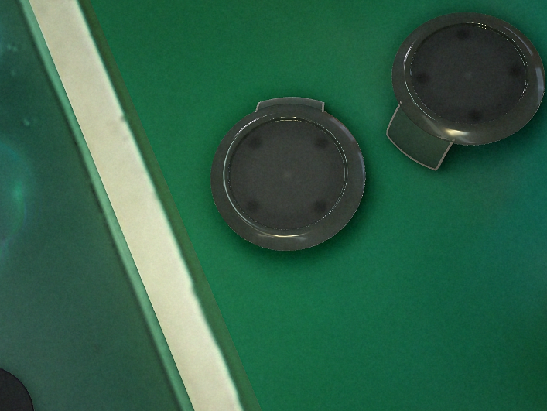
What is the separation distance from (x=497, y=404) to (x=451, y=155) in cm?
15.1

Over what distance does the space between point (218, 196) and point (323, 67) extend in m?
0.107

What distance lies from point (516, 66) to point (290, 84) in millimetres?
132

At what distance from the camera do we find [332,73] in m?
1.143

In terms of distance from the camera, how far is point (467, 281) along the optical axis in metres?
1.087

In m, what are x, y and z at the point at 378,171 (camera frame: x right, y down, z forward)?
(0.061, -0.020, 1.117)

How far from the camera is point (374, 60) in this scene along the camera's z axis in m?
1.144

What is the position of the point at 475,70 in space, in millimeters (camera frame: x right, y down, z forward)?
(116, -78, 1118)

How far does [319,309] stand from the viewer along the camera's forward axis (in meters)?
1.087

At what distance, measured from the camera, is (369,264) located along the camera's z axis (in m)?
1.095

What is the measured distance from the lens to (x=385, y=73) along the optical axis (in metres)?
1.141

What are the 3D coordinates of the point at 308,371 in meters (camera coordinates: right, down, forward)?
(0.019, 0.092, 1.073)

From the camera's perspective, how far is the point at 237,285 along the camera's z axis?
3.594ft

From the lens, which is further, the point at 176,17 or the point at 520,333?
the point at 176,17

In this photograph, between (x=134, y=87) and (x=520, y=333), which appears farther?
(x=134, y=87)

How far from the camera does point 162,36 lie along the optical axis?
1160mm

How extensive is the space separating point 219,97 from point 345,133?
0.085 meters

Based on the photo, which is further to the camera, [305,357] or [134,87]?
[134,87]

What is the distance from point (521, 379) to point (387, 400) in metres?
0.075

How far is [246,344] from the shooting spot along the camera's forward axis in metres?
1.082

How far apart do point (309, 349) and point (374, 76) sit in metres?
0.172
